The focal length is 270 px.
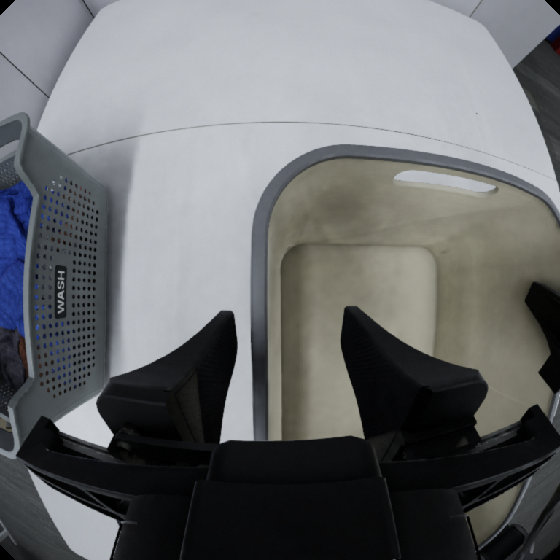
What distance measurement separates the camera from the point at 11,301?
0.242 meters

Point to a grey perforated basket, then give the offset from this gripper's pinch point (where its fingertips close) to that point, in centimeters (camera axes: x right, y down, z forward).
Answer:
(46, 164), offset (-25.0, -14.2, 6.0)

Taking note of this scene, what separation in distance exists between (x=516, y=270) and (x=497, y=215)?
5.9 centimetres

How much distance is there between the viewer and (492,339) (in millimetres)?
212

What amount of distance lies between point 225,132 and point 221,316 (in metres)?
0.331

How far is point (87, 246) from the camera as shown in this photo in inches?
10.79

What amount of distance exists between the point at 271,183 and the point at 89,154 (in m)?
0.424

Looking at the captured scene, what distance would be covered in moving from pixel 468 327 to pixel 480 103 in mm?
483

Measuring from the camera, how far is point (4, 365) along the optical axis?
24.0cm

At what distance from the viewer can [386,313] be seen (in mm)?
324

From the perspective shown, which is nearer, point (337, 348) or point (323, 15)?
point (337, 348)

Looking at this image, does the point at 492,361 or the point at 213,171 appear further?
the point at 213,171

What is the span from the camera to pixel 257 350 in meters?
0.111

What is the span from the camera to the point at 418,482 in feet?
0.099

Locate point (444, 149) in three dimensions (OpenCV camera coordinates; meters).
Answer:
(0.276, -0.218, 0.349)

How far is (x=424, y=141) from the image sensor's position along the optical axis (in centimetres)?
34.8

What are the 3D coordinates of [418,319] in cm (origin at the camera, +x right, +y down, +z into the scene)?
(18.9, 5.3, 32.4)

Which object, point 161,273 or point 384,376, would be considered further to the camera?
point 161,273
